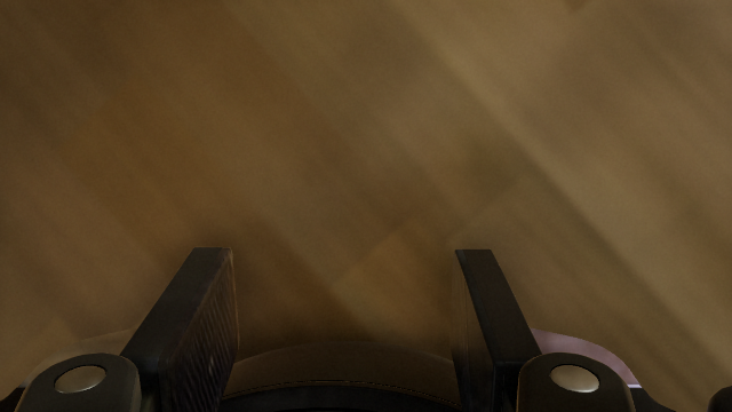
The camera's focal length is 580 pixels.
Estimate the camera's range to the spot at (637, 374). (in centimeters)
Around 12.9 cm.
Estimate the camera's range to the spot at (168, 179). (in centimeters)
Around 13.6 cm.
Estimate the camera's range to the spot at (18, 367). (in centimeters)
Around 14.2 cm.
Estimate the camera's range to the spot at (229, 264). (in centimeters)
Around 10.6 cm.
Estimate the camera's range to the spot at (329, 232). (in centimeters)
Around 13.3 cm.
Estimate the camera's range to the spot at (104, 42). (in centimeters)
Around 13.5 cm.
